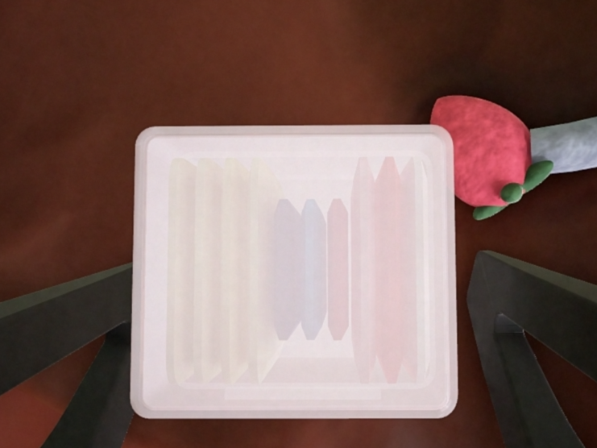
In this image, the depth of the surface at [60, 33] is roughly 0.109 m.
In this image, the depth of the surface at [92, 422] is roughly 0.068 m.
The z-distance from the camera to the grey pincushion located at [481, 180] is 0.080 m.
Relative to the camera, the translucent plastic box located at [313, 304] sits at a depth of 0.060 m.
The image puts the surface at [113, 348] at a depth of 0.077 m.
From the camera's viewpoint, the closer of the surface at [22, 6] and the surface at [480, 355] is the surface at [480, 355].
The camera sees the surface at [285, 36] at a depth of 0.104 m.
